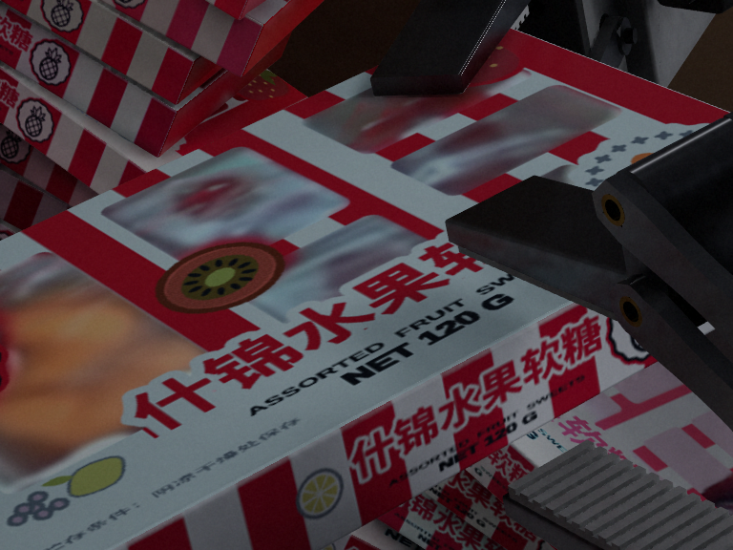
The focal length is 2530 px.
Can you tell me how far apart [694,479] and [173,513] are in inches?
19.21

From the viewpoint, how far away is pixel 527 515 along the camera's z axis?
519mm

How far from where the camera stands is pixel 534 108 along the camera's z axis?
23.15 inches

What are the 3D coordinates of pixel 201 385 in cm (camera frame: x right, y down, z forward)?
(-3.3, 2.2, 50.6)

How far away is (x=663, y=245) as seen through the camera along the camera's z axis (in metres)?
0.428

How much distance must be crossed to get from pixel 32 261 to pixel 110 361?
0.180ft

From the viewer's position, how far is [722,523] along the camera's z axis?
0.495m

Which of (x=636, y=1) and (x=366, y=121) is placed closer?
(x=366, y=121)

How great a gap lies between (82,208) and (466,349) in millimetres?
125

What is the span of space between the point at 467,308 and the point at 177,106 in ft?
1.832

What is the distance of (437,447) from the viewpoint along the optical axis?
49.9cm

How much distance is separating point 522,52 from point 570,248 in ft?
0.511

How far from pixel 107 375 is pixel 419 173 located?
0.094m

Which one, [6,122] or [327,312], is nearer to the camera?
[327,312]

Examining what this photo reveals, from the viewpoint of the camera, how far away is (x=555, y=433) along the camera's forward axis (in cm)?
91.8

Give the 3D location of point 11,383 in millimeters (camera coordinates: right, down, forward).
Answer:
(-73, 22, 521)

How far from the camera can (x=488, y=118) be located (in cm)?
58.8

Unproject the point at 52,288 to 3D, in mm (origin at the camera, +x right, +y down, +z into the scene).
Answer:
(-69, 3, 554)

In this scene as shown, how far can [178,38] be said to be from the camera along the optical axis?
104.3cm

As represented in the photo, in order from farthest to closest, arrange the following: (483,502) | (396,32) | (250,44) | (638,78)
1. (396,32)
2. (250,44)
3. (483,502)
4. (638,78)

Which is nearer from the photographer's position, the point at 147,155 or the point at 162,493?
the point at 162,493

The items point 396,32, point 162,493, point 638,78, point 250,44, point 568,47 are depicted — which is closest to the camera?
point 162,493

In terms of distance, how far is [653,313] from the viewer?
43.9 centimetres
